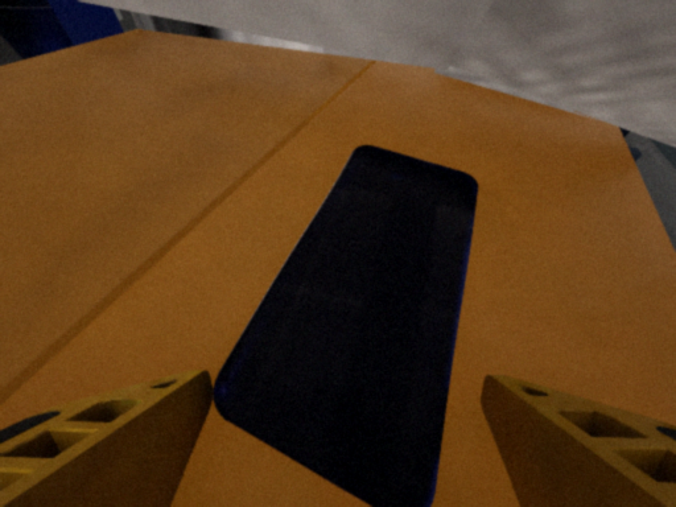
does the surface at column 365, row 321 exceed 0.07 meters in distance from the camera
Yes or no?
yes
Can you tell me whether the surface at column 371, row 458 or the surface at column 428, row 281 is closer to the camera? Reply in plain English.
That would be the surface at column 371, row 458.
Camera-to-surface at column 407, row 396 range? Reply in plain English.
0.090 meters.
